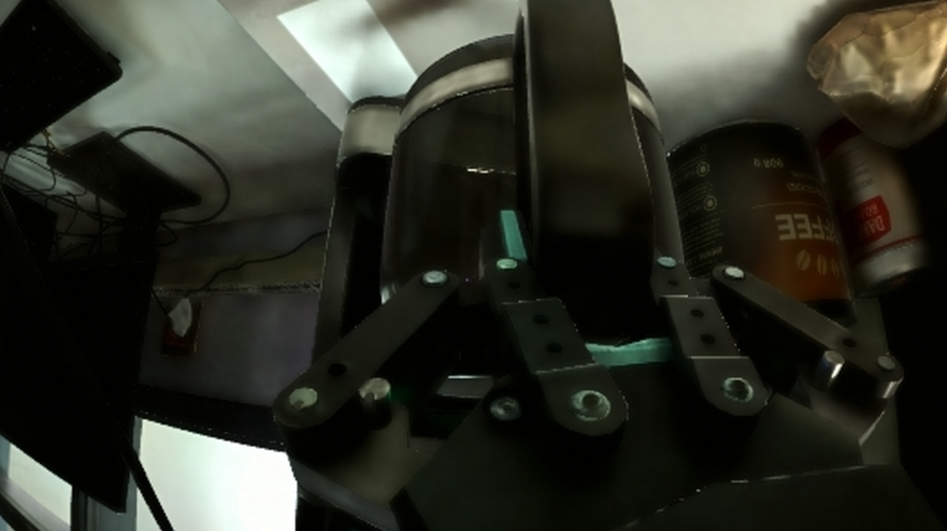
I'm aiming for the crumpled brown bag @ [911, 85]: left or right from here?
It's right for the crumpled brown bag @ [911, 85].
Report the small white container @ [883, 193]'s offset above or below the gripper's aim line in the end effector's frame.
Move the gripper 0.033 meters down.
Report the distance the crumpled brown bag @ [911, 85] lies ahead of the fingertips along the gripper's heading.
About 0.073 meters, forward only.
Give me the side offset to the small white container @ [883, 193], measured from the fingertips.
0.295 meters to the right.
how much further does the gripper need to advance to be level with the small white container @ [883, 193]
Still 0.124 meters.
